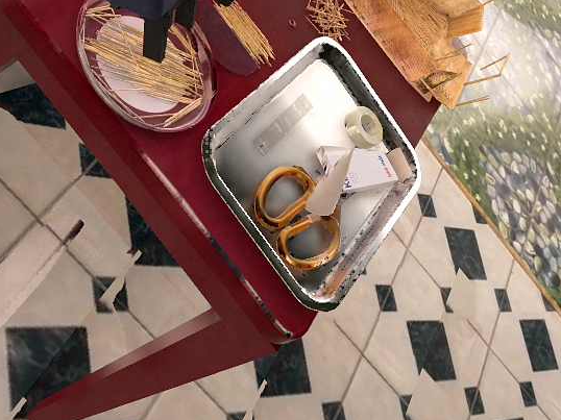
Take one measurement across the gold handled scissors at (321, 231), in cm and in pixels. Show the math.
True size ~ 4.9 cm
Opposite edges: (310, 213), (335, 255)
Size in the image = sqrt((335 - 310)**2 + (255 - 213)**2) = 49 px
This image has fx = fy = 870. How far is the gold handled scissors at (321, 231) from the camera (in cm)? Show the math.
Distance from the camera = focal length * true size / size in the image = 870 * 4.9 / 49 = 87.0 cm
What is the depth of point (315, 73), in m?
0.992
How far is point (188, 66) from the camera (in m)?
0.852
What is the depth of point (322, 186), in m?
0.866
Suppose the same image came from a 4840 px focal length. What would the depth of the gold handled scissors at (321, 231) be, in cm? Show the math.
Distance from the camera = focal length * true size / size in the image = 4840 * 4.9 / 49 = 484.0 cm
